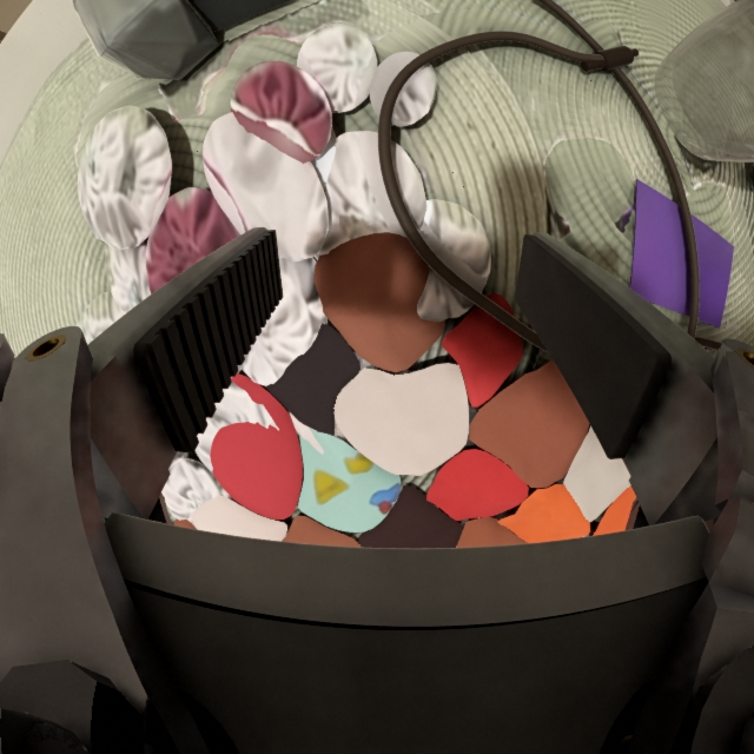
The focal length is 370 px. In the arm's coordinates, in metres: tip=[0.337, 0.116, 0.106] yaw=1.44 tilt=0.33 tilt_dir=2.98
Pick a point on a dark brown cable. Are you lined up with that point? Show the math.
Dark brown cable: pixel (601, 55)
Spot straight below the gripper: (396, 257)
Gap right in the picture: about 0.108 m
Gap up in the picture: about 0.122 m
Picture right, in the arm's axes = (cos(yaw), sin(yaw)) = (cos(1.44), sin(1.44)) = (0.130, 0.991)
Picture up, in the arm's axes = (-sin(yaw), cos(yaw)) = (-0.991, 0.130)
Move = gap right * picture right + gap up * picture up = 0.108 * (0.130, 0.991) + 0.122 * (-0.991, 0.130) = (-0.107, 0.123) m
Goal = tip + move = (0.337, 0.116) + (-0.107, 0.123) = (0.230, 0.239) m
Distance to move = sqrt((-0.107)^2 + 0.123^2) = 0.163 m
Lined up (within 0.02 m)? 0.163 >= 0.02, so no
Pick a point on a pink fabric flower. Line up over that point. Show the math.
Pink fabric flower: pixel (284, 87)
Spot straight below the gripper: (396, 257)
Gap right in the picture: about -0.049 m
Gap up in the picture: about 0.078 m
Picture right, in the arm's axes = (cos(yaw), sin(yaw)) = (cos(1.44), sin(1.44)) = (0.130, 0.991)
Picture up, in the arm's axes = (-sin(yaw), cos(yaw)) = (-0.991, 0.130)
Move = gap right * picture right + gap up * picture up = -0.049 * (0.130, 0.991) + 0.078 * (-0.991, 0.130) = (-0.084, -0.038) m
Goal = tip + move = (0.337, 0.116) + (-0.084, -0.038) = (0.253, 0.078) m
Distance to move = sqrt((-0.084)^2 + (-0.038)^2) = 0.092 m
Already lined up (within 0.02 m)? 0.092 >= 0.02, so no
